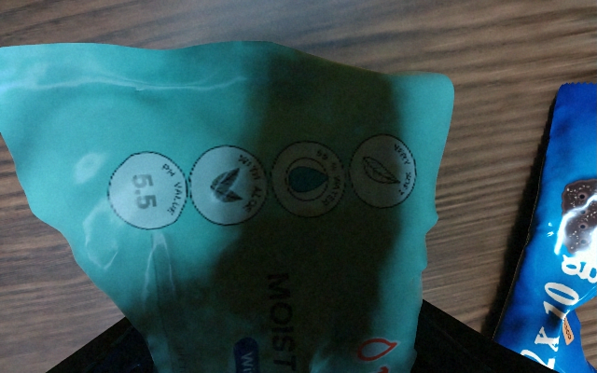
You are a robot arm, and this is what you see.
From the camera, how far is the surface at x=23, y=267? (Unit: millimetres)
171 mm
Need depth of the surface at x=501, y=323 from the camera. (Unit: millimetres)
189 mm
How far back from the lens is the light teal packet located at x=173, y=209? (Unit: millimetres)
61 mm
